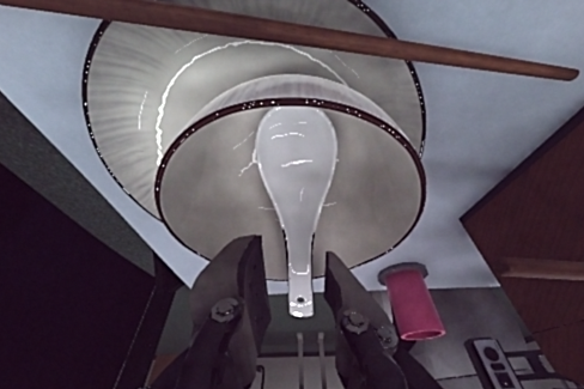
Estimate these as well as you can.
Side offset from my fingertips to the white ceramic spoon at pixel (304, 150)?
right by 0.4 centimeters
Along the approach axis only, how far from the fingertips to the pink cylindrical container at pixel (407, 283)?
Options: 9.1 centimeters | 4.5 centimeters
9.1 centimeters
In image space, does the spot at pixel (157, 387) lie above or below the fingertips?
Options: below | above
below
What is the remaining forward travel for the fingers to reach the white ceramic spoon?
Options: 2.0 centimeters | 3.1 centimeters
3.1 centimeters
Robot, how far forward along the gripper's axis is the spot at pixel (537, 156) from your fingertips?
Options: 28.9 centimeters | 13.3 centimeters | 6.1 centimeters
6.1 centimeters
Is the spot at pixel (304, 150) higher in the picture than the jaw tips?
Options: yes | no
yes
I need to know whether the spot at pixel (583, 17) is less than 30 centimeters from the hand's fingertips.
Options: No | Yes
Yes
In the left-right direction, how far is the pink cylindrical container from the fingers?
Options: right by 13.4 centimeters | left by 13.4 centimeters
right by 13.4 centimeters
